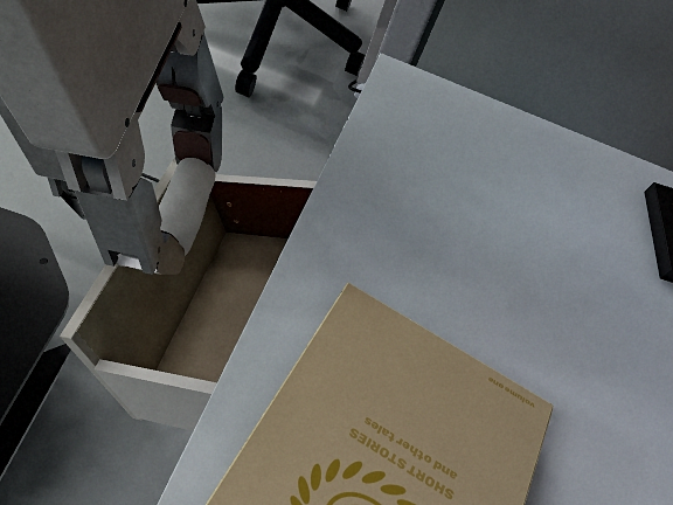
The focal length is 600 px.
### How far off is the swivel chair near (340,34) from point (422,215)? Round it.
1.33 m.

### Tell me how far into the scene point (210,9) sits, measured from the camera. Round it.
1.83 m.

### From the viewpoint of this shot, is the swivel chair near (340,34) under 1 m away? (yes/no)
No.

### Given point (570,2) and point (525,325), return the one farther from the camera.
Point (570,2).

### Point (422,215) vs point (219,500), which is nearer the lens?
Point (219,500).

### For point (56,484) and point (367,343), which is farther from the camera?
Point (56,484).

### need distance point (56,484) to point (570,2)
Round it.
1.11 m.

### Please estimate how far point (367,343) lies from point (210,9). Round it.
1.69 m.

